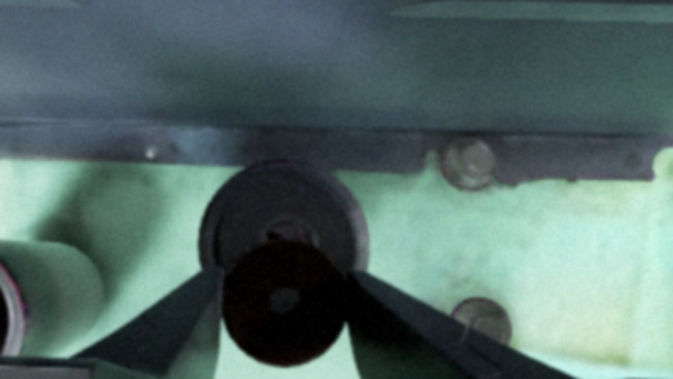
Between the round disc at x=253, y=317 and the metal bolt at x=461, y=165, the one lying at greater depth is the metal bolt.
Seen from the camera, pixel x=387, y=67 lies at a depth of seventeen centimetres.
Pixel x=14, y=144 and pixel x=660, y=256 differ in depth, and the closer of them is pixel x=14, y=144.
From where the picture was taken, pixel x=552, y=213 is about twenty-six centimetres away.
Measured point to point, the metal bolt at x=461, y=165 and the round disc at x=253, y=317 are sixteen centimetres apart.
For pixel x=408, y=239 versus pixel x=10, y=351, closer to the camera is pixel x=10, y=351.
